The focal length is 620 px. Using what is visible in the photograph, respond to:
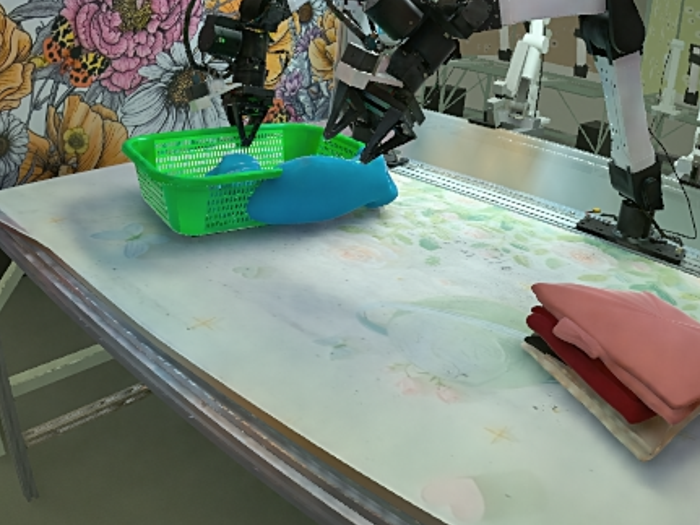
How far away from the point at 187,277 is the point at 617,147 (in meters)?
0.690

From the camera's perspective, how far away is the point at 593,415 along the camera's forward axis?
555mm

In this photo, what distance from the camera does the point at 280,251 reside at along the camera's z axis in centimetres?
83.5

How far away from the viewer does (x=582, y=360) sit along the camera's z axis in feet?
1.910

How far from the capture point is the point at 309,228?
0.920 m

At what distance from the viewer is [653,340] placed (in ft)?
1.870

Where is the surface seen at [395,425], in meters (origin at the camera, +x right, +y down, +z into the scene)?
(0.040, 0.142, 0.525)

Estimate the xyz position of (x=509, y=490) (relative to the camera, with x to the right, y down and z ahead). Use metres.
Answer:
(0.127, 0.182, 0.458)

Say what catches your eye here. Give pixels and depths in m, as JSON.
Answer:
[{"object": "green plastic basket", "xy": [176, 197], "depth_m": 0.802}]

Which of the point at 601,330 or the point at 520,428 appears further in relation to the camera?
the point at 601,330

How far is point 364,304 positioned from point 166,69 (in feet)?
2.628

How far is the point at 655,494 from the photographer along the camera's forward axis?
0.453 meters

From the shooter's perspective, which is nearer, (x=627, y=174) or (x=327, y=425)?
(x=327, y=425)

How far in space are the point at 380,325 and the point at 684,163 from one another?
132.0 centimetres

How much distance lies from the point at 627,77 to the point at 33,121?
104.2 cm

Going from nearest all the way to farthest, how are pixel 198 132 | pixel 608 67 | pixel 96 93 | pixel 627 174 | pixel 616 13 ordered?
1. pixel 616 13
2. pixel 608 67
3. pixel 627 174
4. pixel 198 132
5. pixel 96 93

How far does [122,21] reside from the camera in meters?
1.108

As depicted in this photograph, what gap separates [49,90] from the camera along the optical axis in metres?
1.042
